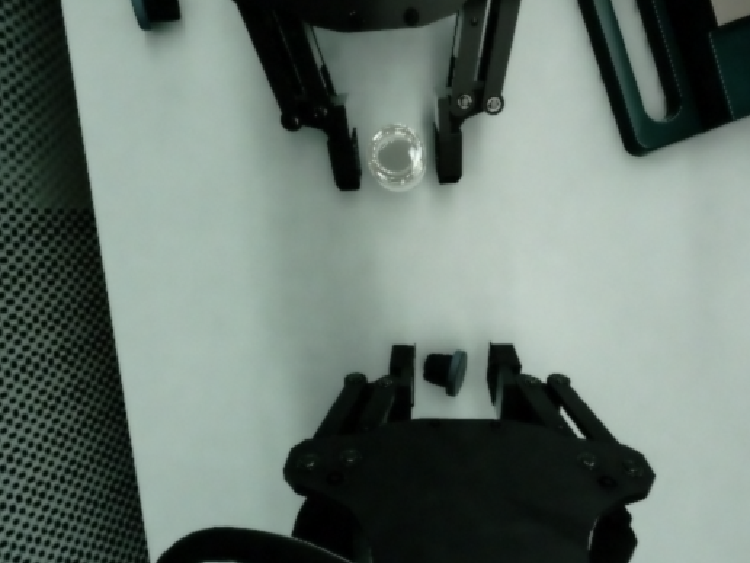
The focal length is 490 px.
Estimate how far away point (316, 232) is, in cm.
19.8
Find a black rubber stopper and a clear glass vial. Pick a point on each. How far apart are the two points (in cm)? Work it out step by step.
Black rubber stopper: pixel (438, 373), depth ≈ 19.2 cm
Clear glass vial: pixel (390, 163), depth ≈ 19.4 cm
Difference in the image plane ≈ 8.5 cm
Depth difference = 19.4 − 19.2 = 0.2 cm
Total distance = √(difference in the image plane² + depth difference²) = √(8.5² + 0.2²) = 8.5 cm
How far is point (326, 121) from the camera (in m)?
0.164
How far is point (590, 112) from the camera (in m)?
0.193
